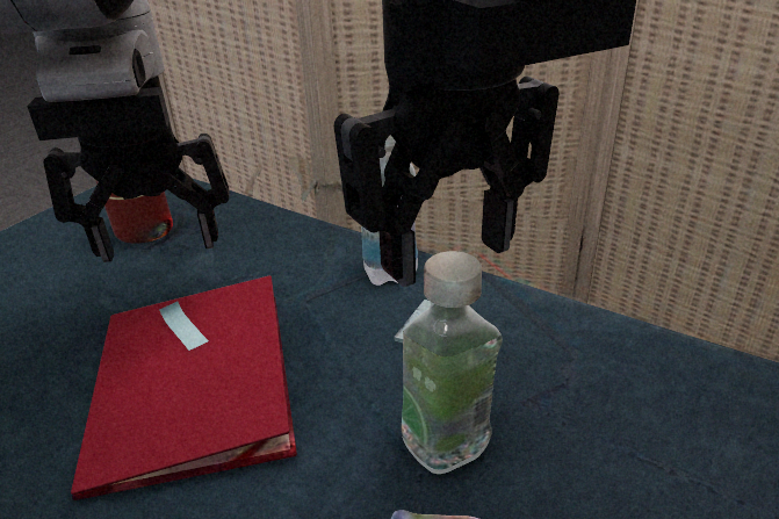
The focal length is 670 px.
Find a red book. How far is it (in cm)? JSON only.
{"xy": [164, 390], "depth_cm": 55.0}
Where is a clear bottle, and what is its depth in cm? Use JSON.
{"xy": [456, 431], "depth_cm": 49.0}
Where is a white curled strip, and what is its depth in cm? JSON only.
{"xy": [171, 311], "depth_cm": 62.3}
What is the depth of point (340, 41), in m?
1.06
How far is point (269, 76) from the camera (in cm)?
116.5
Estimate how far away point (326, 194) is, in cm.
122.2
